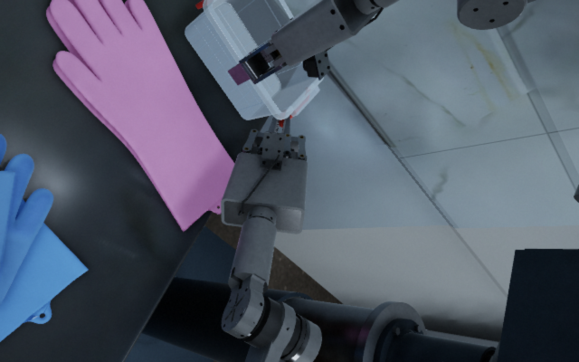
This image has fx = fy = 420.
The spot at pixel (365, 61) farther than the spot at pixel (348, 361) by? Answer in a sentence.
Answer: The camera's distance to the spot at pixel (365, 61) is greater than its distance to the spot at pixel (348, 361) by 21.1 cm.
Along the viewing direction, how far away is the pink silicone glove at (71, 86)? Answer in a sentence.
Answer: The distance between the lens and the pink silicone glove at (71, 86) is 50.2 cm.
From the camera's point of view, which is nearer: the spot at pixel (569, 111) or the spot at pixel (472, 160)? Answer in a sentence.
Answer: In the depth comparison of the spot at pixel (569, 111) and the spot at pixel (472, 160), the closer one is the spot at pixel (569, 111).
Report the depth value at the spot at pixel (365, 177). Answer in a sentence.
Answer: The spot at pixel (365, 177) lies at roughly 109.9 cm from the camera.
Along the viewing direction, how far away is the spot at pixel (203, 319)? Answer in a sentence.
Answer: The depth of the spot at pixel (203, 319) is 81.7 cm.
